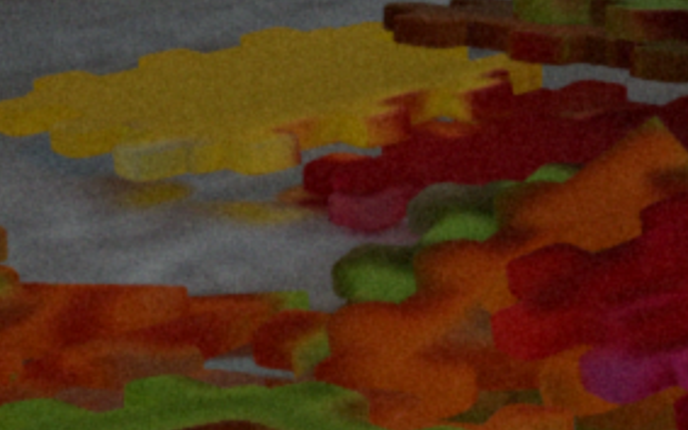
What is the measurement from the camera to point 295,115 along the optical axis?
40.6 centimetres

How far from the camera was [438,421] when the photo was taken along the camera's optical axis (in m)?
0.311

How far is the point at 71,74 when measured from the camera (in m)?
0.440

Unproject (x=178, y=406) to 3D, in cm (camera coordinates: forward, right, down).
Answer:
(30.1, -1.3, 1.6)

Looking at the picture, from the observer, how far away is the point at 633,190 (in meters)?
0.356

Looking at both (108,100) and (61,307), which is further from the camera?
(108,100)

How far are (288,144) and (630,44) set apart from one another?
44 millimetres

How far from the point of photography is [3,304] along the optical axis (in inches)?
13.44

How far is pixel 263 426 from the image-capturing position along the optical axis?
29.5 centimetres

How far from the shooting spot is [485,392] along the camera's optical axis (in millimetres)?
327

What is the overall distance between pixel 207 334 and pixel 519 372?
0.122 ft

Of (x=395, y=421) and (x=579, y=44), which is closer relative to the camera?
(x=395, y=421)

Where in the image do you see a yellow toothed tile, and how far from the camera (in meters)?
(144, 115), 0.414 meters

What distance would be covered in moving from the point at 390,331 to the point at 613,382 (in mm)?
30

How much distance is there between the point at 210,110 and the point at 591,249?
7.5 cm

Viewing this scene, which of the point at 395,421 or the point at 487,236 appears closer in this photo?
the point at 395,421

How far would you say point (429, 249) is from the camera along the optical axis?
1.145 ft

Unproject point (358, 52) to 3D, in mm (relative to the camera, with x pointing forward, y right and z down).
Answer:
(435, 2, -19)
